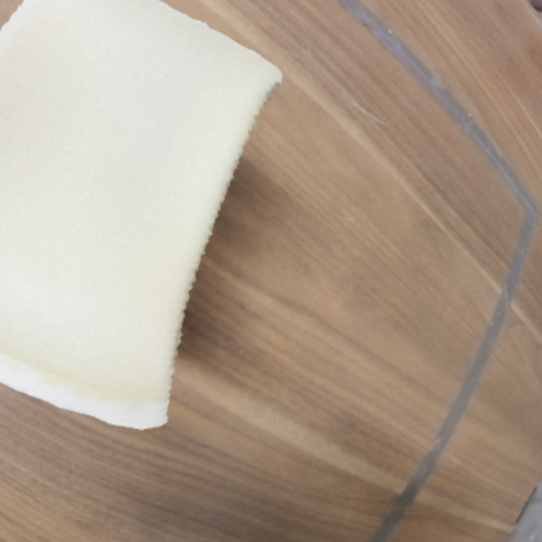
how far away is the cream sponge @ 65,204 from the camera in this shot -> 8.7cm
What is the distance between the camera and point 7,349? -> 8.5cm
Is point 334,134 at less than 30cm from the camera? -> yes
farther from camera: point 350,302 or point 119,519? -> point 350,302
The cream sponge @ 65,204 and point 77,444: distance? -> 15.7cm
